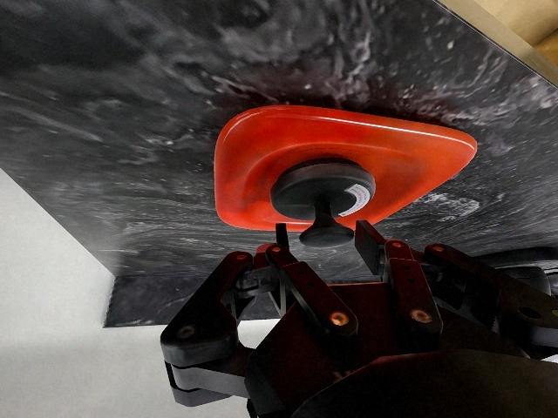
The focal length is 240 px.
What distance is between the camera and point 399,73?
101mm

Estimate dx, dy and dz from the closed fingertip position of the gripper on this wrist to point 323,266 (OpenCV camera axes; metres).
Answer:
(0.063, 0.104, 0.330)

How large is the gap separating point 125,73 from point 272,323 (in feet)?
2.075

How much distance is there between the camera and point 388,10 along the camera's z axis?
0.261 ft

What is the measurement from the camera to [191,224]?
0.822 ft

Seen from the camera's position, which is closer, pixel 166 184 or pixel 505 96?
pixel 505 96

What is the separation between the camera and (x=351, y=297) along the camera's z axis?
9.2 cm

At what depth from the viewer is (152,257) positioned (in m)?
0.373

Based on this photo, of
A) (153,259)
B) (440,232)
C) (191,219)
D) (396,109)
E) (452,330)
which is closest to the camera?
(452,330)

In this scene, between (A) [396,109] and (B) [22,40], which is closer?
(B) [22,40]

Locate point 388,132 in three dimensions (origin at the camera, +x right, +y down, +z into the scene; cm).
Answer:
(5.1, -3.5, 11.1)

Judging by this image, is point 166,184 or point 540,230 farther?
point 540,230

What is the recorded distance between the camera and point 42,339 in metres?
0.439

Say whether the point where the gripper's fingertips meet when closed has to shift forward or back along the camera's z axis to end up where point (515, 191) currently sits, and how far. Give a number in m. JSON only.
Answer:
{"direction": "forward", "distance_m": 0.035}

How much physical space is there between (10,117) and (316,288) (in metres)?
0.161

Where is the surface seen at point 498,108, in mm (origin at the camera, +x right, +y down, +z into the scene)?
(111, -51, 121)

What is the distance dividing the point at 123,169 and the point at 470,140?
0.202 metres

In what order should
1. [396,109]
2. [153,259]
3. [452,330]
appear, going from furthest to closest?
[153,259] → [396,109] → [452,330]

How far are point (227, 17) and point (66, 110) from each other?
0.089 m

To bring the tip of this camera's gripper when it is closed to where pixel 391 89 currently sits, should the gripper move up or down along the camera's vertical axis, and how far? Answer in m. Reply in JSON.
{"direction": "up", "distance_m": 0.072}

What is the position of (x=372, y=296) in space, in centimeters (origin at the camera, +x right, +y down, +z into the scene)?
(3.6, 3.4, 9.2)

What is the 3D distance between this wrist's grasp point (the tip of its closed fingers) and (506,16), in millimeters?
271

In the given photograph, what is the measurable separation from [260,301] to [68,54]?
0.605 meters

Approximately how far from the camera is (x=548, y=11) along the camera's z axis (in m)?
0.219

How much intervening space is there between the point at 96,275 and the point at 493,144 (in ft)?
2.167

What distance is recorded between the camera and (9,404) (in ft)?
1.295

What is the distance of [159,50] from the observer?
0.088 m
